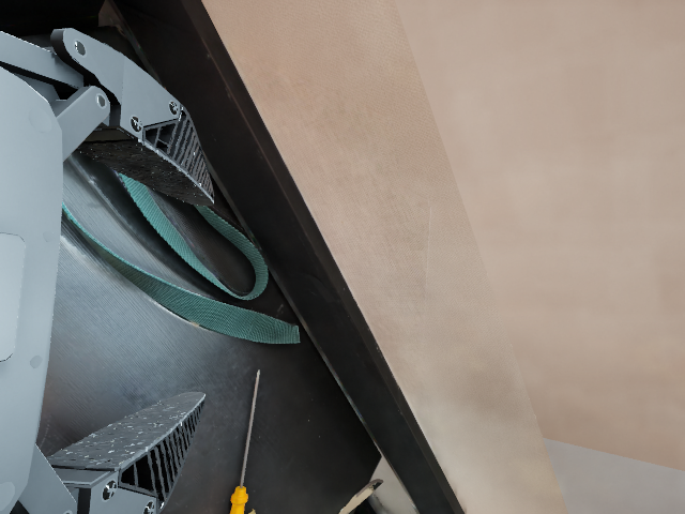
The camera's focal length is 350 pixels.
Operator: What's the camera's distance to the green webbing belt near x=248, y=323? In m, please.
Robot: roughly 0.41 m
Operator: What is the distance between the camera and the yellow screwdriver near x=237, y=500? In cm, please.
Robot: roughly 37 cm
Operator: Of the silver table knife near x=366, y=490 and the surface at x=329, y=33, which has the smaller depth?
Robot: the surface at x=329, y=33
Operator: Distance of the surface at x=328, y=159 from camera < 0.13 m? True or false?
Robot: false
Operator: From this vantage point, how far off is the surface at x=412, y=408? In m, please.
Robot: roughly 0.48 m
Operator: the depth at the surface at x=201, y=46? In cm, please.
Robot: roughly 30 cm
